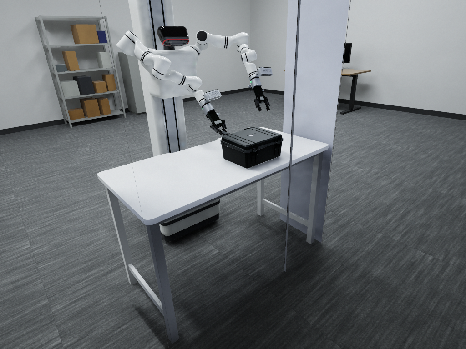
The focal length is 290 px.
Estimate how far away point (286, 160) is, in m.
1.55
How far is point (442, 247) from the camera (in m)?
1.97
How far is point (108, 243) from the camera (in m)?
2.14
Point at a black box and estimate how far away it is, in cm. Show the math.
Location: (241, 143)
Endpoints: (222, 151), (282, 143)
Size in the image = √((282 - 222)² + (151 - 143)²) = 61 px
Real size ≈ 31.9 cm
Distance from the camera = focal length × real size / size in the image = 290 × 31.9 / 61 = 151.7 cm
